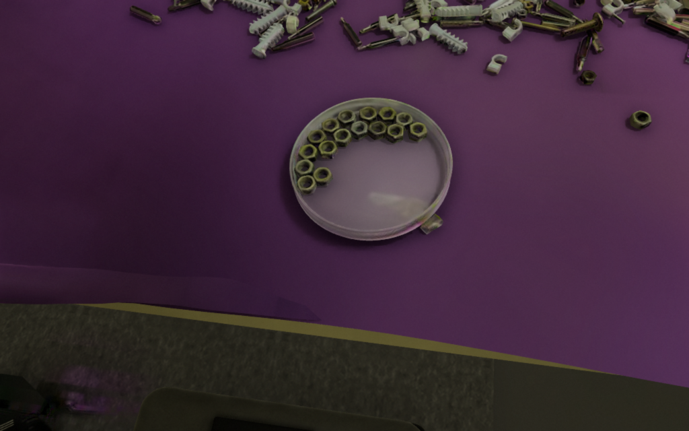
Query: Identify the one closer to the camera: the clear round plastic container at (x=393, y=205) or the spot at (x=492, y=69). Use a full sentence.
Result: In this photo, of the clear round plastic container at (x=393, y=205) and the spot at (x=492, y=69), the one closer to the camera is the clear round plastic container at (x=393, y=205).
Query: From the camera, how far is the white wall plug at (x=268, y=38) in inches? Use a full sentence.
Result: The distance from the camera to the white wall plug at (x=268, y=38) comes out to 13.7 inches.
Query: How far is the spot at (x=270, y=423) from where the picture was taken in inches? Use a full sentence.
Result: From the viewpoint of this photo, the spot at (x=270, y=423) is 32.4 inches away.
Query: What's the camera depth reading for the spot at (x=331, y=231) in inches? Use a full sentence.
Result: The z-distance from the camera to the spot at (x=331, y=231) is 11.0 inches.
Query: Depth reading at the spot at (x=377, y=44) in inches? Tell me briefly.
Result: The depth of the spot at (x=377, y=44) is 13.6 inches.
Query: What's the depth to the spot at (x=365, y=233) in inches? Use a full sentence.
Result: Seen from the camera, the spot at (x=365, y=233) lies at a depth of 10.6 inches.
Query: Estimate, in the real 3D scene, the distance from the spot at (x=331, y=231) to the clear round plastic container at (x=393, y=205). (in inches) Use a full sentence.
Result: The Euclidean distance from the spot at (x=331, y=231) to the clear round plastic container at (x=393, y=205) measures 1.5 inches.
